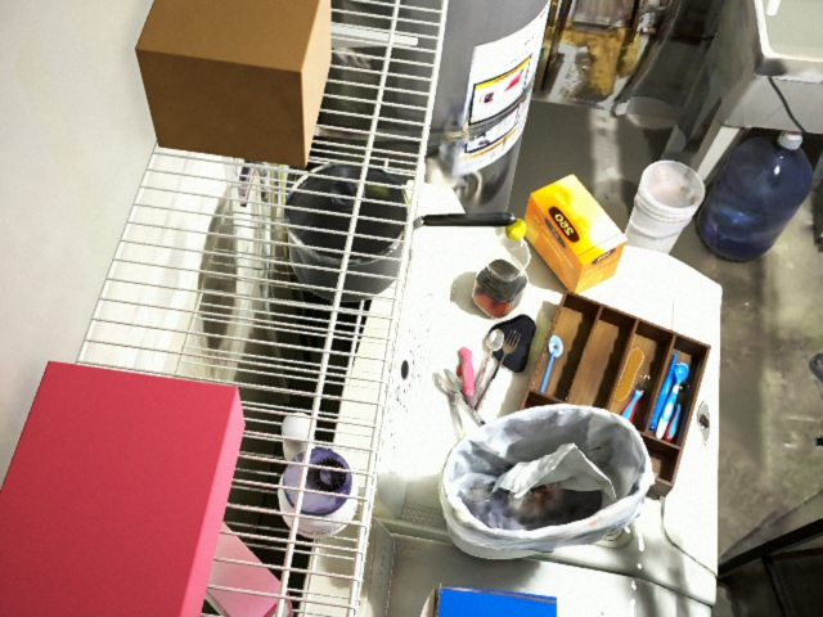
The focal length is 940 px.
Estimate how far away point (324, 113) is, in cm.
209.3
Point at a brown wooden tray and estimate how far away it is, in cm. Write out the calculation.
Location: (605, 348)
Opposite edges: (536, 362), (690, 422)
Span in pixels = √((690 - 536)² + (422 - 362)²) = 165 px
True span ≈ 29.6 cm
Depth = focal length · true span / span in pixels = 940 · 29.6 / 165 = 168.6 cm
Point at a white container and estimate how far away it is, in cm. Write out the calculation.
Location: (653, 216)
Opposite edges: (635, 198), (691, 216)
Span in pixels = √((691 - 635)² + (216 - 198)²) = 59 px
True span ≈ 16.8 cm
Depth = focal length · true span / span in pixels = 940 · 16.8 / 59 = 267.7 cm
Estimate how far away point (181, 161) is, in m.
1.253
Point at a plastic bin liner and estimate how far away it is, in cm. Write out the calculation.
Location: (580, 422)
Opposite edges: (441, 502), (648, 456)
Span in pixels = √((648 - 441)² + (502 - 456)²) = 212 px
True span ≈ 31.8 cm
Depth = focal length · true span / span in pixels = 940 · 31.8 / 212 = 141.0 cm
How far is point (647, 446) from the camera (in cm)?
167.1
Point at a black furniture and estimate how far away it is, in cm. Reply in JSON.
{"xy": [782, 544], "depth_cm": 218.4}
